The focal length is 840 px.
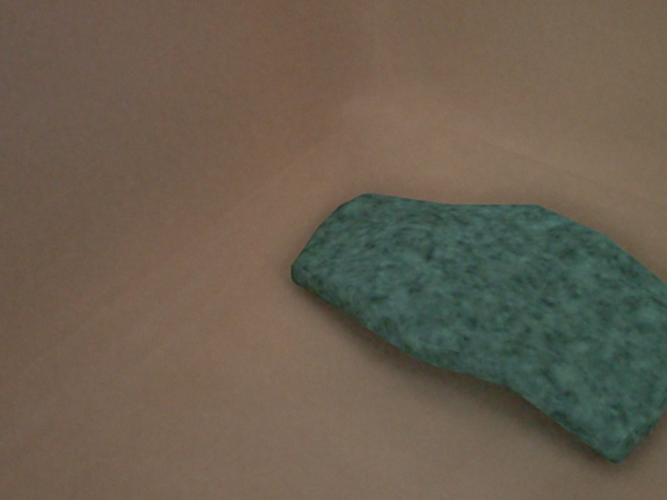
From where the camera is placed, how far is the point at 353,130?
257 mm

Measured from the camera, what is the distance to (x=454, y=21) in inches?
9.63

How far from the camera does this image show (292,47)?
23.6 cm

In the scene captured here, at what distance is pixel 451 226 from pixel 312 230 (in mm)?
41

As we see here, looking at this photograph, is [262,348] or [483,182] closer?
[262,348]

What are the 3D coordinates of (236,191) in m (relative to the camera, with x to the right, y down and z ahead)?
(-0.026, -0.016, 0.229)

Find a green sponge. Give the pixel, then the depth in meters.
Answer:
(535, 264), 0.203 meters

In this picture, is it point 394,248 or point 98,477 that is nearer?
point 98,477

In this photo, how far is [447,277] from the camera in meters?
0.196

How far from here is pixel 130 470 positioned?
0.177 m

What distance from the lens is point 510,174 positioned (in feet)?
0.808

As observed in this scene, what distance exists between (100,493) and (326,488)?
46mm

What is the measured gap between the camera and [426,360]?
0.185m

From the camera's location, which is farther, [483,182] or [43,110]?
[483,182]

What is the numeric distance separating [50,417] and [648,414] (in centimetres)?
12.8

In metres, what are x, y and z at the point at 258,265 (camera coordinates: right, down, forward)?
(-0.020, 0.004, 0.223)

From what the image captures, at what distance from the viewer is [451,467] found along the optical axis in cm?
18.1

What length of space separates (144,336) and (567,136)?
129 mm
